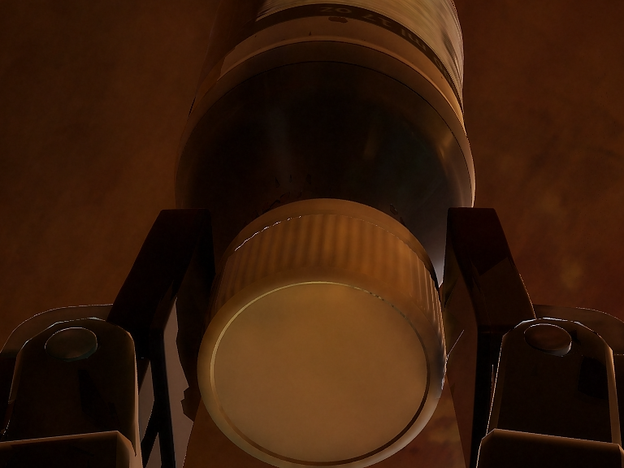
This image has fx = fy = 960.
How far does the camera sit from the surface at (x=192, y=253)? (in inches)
4.9
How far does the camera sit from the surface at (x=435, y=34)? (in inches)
8.0
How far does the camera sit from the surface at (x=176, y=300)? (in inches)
4.5
